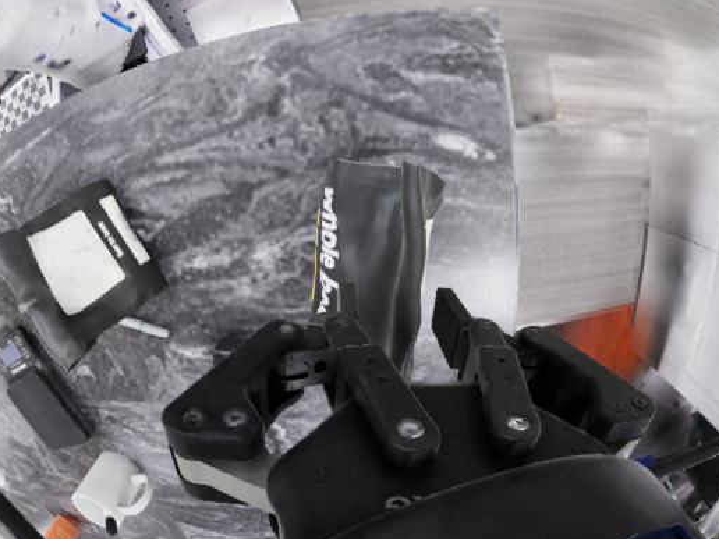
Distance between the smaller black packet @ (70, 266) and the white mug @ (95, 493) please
345 millimetres

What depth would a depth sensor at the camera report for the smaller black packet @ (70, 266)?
233 millimetres

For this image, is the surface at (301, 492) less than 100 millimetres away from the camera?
yes

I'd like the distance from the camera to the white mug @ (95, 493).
335 millimetres

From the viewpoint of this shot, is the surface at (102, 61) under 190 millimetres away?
no

